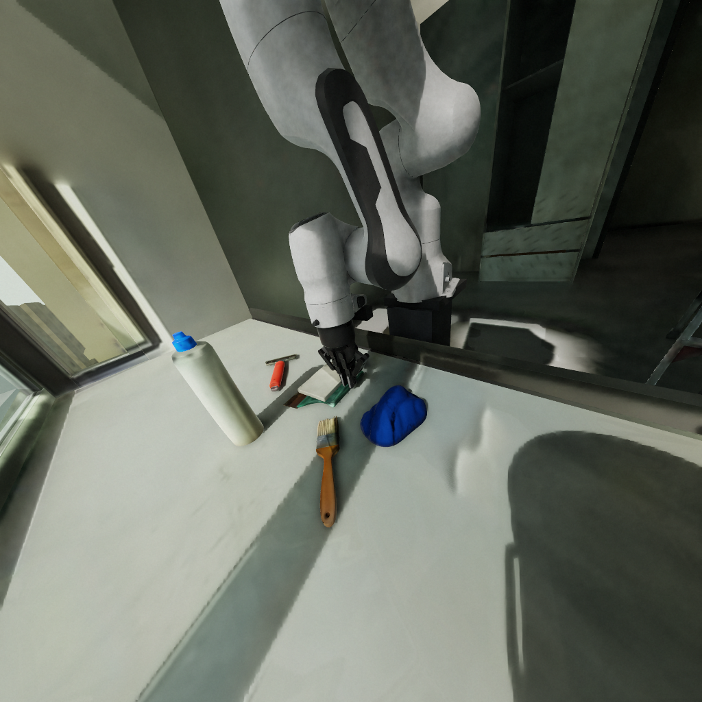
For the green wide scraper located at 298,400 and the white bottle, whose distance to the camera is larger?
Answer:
The green wide scraper
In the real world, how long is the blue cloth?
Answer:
About 12.2 cm
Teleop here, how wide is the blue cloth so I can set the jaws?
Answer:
About 7.6 cm
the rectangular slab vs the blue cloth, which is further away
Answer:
The rectangular slab
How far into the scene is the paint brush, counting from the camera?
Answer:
About 37.5 cm
